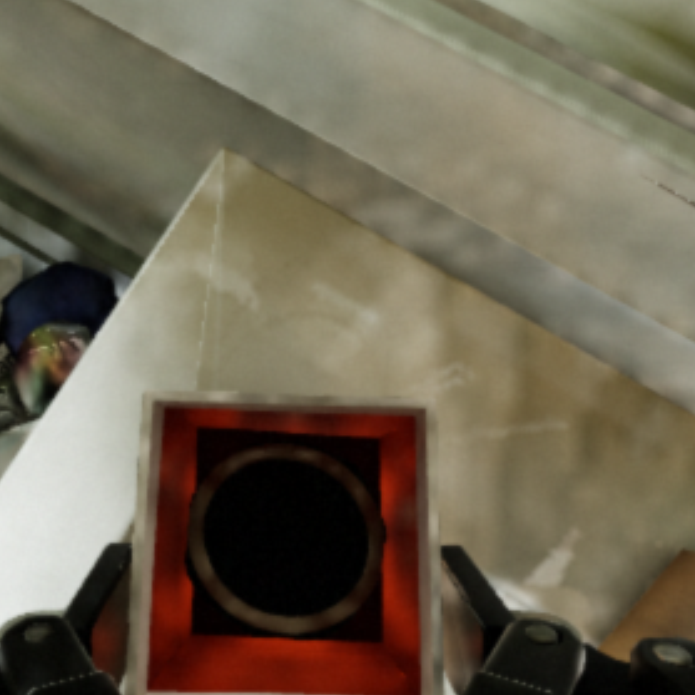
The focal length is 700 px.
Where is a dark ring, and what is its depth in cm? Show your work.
Position in the image: (359, 599)
Edge pixels: (187, 538), (382, 538)
Size in the image = 382 − 187 = 195 px
Actual size ≈ 5.3 cm
Depth = focal length × actual size ÷ size in the image = 700 × 5.3 ÷ 195 = 19.0 cm
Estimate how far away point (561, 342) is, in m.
0.264
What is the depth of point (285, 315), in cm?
26.7
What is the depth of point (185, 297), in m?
0.269
